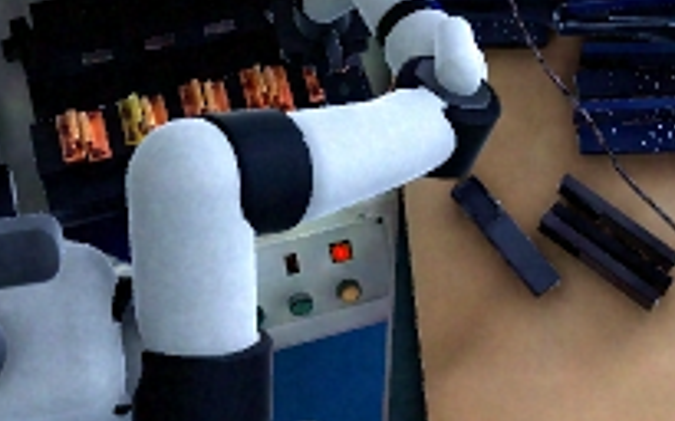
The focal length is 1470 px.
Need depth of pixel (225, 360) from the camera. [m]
0.98 m.

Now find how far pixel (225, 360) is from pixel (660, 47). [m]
0.86 m.

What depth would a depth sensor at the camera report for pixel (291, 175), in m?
0.99 m.

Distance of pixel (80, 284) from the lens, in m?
0.99 m.

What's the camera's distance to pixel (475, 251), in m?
1.61 m.

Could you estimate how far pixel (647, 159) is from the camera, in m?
1.65 m.

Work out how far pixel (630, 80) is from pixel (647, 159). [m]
0.10 m.

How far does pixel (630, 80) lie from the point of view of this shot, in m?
1.67 m.

